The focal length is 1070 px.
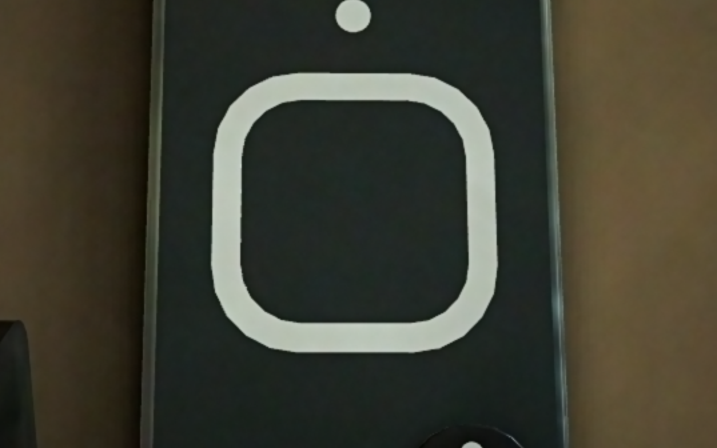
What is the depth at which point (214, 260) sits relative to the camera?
0.186m

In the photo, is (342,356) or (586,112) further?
(586,112)

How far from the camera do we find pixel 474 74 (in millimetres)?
194

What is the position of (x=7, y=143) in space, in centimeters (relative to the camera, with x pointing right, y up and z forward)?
(-6.6, 1.5, 19.9)

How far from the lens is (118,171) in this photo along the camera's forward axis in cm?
19.9

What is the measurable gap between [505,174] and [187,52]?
0.061 meters

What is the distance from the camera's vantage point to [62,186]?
0.198 metres

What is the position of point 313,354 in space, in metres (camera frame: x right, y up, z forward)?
(-0.008, -0.022, 0.185)

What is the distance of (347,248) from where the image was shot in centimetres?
18.8

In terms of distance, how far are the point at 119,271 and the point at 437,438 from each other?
6.5cm

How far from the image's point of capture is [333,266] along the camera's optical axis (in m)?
0.188

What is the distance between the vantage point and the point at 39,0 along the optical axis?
203 mm

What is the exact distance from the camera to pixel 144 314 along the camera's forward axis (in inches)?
7.33

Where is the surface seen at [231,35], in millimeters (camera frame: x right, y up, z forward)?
(-23, 34, 193)

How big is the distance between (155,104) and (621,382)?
3.87 inches

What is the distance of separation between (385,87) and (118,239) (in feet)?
0.186

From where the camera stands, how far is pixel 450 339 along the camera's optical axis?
187mm

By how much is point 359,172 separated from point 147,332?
46 mm

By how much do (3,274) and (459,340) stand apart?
0.084 metres

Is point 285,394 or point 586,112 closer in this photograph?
point 285,394
